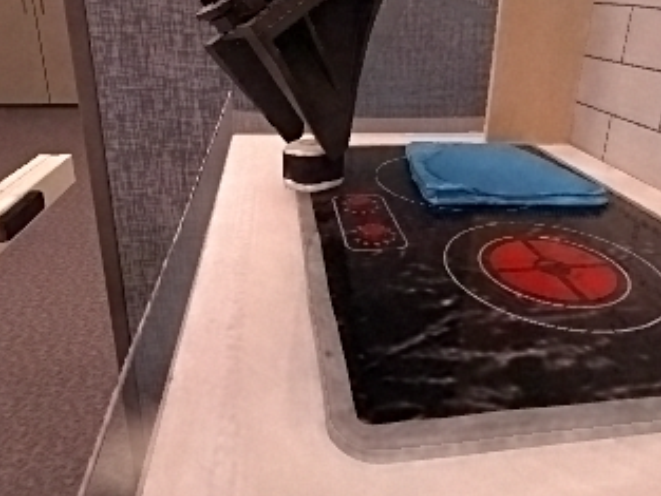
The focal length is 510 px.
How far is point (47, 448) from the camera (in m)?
0.880
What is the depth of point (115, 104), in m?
0.479
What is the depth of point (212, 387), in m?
0.152
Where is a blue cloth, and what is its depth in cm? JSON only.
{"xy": [514, 180], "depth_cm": 30.1}
